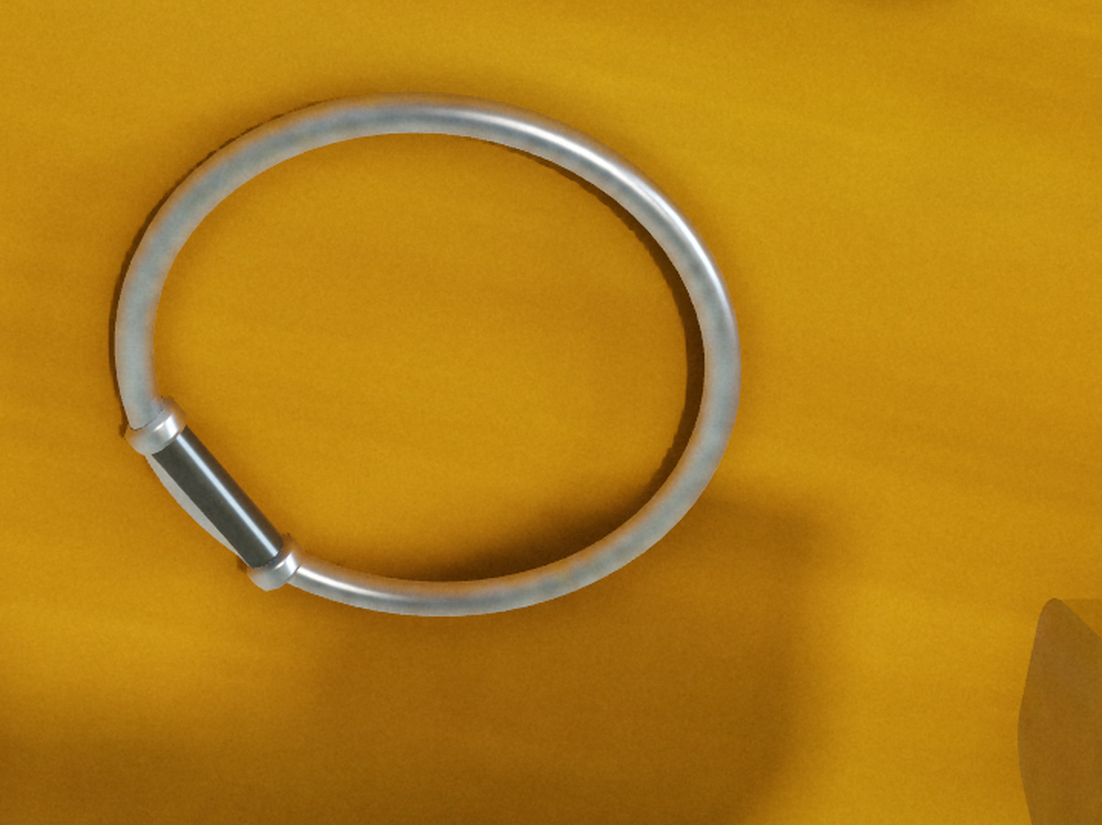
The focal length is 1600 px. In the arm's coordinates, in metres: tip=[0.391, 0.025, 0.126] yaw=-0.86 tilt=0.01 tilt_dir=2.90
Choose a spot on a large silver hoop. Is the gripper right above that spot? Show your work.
Large silver hoop: pixel (145, 273)
Where the gripper would land: (522, 383)
Error right in the image ≈ -0.030 m
Error up in the image ≈ 0.013 m
Image right, in the arm's axes = (cos(yaw), sin(yaw)) = (cos(-0.86), sin(-0.86)) = (0.652, -0.758)
Image up, in the arm's axes = (-sin(yaw), cos(yaw)) = (0.758, 0.652)
Move = error right × image right + error up × image up = -0.030 × (0.652, -0.758) + 0.013 × (0.758, 0.652) = (-0.010, 0.031) m
New position = tip + move = (0.391, 0.025) + (-0.010, 0.031) = (0.381, 0.056) m
Length of the move = √((-0.010)² + 0.031²) = 0.033 m
Lined up (within 0.02 m)? 0.033 ≥ 0.02, so no
